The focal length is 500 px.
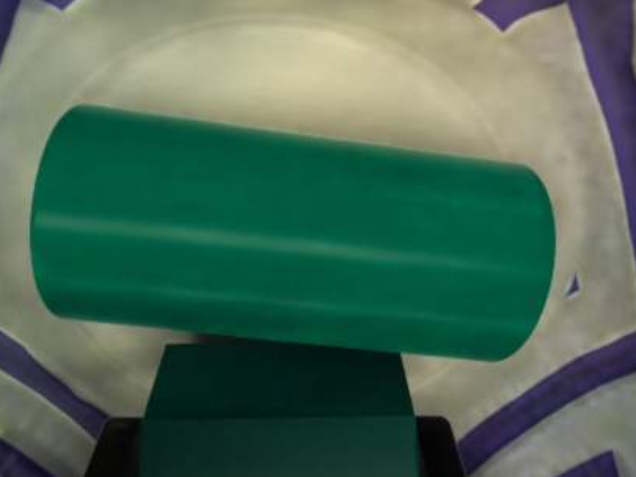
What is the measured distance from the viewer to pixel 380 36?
0.230 ft

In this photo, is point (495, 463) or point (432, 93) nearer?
point (432, 93)

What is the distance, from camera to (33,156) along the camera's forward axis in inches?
3.04

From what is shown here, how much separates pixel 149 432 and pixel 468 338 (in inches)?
1.85

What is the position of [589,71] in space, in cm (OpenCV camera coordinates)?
(3.3, -2.0, 6.4)

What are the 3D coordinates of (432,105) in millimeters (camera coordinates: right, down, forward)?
(17, -19, 75)

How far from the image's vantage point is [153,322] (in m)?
0.062

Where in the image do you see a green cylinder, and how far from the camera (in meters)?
[192, 204], 0.055 meters

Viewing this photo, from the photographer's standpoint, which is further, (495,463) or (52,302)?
(495,463)

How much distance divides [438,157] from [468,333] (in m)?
0.023

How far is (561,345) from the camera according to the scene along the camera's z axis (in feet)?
0.306

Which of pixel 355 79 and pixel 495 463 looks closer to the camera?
pixel 355 79

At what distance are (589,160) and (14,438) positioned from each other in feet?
0.358

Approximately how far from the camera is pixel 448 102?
7.5 centimetres

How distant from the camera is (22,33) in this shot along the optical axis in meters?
0.062

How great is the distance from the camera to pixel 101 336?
98mm

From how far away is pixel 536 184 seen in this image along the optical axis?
0.211 ft
